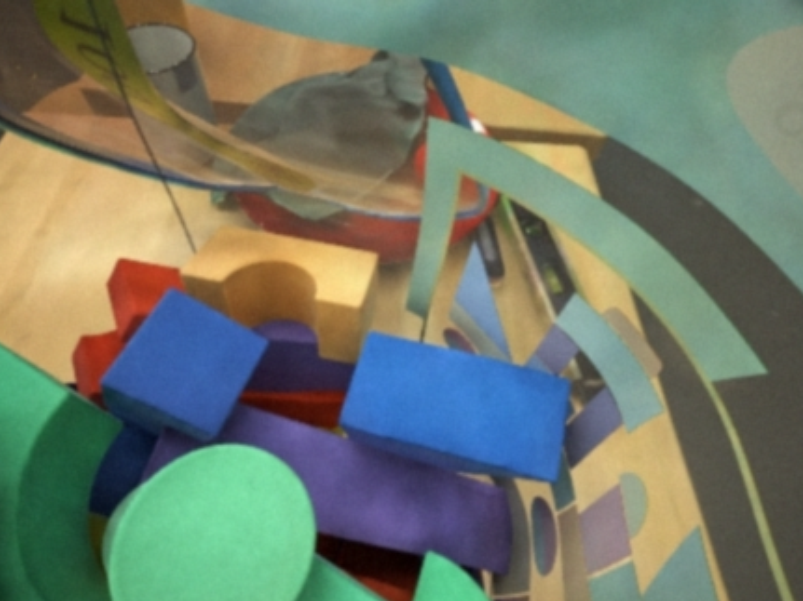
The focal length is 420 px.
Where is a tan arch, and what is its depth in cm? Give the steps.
Location: (267, 270)
Endpoints: (179, 271), (374, 310)
Span in pixels = √((374 - 179)² + (310 - 271)²) = 199 px
Physical span ≈ 8.1 cm
Depth = focal length × physical span / span in pixels = 420 × 8.1 / 199 = 17.1 cm
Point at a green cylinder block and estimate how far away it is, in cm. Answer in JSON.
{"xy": [187, 564], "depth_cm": 7.7}
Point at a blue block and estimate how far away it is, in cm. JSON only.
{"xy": [192, 341], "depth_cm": 13.9}
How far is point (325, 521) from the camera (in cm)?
16.4
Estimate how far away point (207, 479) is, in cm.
8.4
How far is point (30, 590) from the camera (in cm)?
9.8
